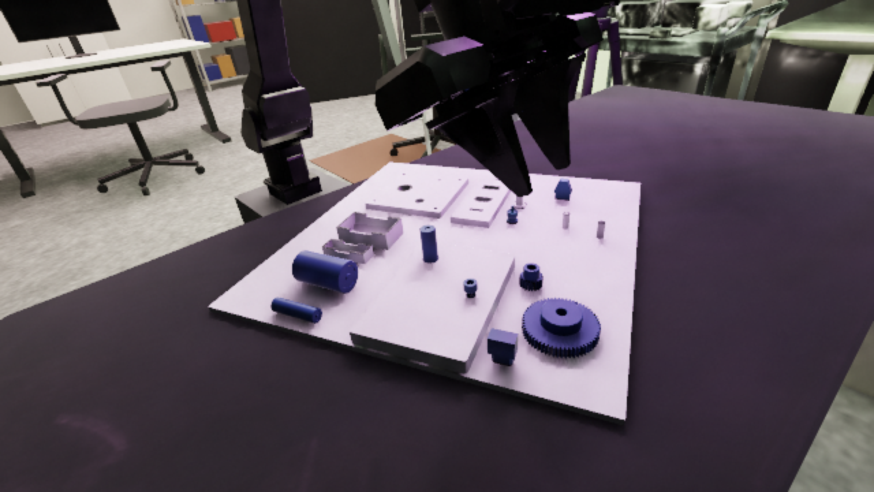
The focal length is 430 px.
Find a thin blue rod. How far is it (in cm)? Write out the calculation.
Location: (298, 313)
Endpoints: (271, 303), (321, 317)
Size in the image = √((321 - 271)² + (317 - 303)²) = 52 px
True size ≈ 5.0 cm
Distance = focal length × true size / size in the image = 430 × 5.0 / 52 = 41.3 cm
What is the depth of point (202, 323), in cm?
41.6
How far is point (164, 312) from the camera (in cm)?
43.6
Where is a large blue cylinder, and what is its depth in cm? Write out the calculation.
Location: (336, 269)
Endpoints: (292, 262), (357, 279)
Size in the image = √((357 - 292)² + (279 - 262)²) = 67 px
True size ≈ 6.7 cm
Distance = focal length × true size / size in the image = 430 × 6.7 / 67 = 43.0 cm
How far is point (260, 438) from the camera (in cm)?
30.5
